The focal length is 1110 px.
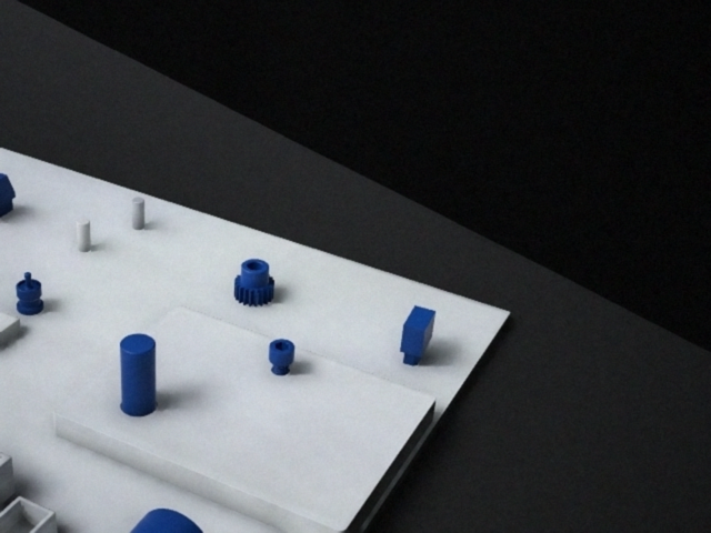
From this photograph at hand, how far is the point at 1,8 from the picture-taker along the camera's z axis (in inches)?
39.53

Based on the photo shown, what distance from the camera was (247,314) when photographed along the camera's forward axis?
2.004ft

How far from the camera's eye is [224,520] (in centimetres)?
47.7

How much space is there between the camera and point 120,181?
743 mm

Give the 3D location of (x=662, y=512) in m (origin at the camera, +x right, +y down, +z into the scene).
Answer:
(0.143, 0.114, 0.514)

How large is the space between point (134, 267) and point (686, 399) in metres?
0.317

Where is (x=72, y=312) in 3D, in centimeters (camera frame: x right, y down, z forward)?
(-15.3, 2.5, 59.8)

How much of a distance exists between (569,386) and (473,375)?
51 millimetres

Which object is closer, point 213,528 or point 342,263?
point 213,528

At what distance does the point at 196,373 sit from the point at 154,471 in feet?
0.203

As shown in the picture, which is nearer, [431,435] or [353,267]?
[431,435]

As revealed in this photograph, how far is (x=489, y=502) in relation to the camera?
0.509 metres

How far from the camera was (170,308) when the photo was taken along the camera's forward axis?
2.000ft

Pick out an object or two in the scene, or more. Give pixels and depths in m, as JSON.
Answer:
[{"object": "blue cylinder peg", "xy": [144, 389], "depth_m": 0.503}]

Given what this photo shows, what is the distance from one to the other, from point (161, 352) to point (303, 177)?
251 mm

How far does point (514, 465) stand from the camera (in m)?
0.532

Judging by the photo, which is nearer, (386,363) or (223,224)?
(386,363)

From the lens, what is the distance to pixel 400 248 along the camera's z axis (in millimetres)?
700
